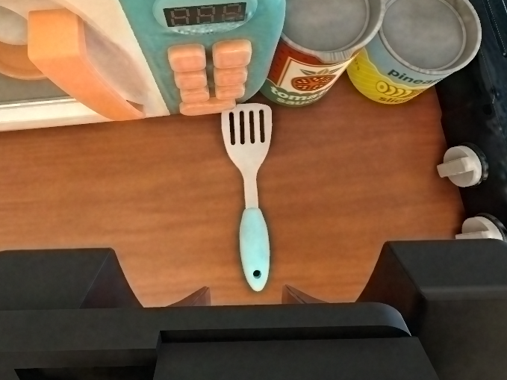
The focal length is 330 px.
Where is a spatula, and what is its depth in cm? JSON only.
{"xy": [250, 245], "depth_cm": 21.8}
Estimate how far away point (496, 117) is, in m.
0.21
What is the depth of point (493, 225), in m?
0.21
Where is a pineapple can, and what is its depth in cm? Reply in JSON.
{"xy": [437, 16], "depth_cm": 21.5}
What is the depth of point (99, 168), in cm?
23.2
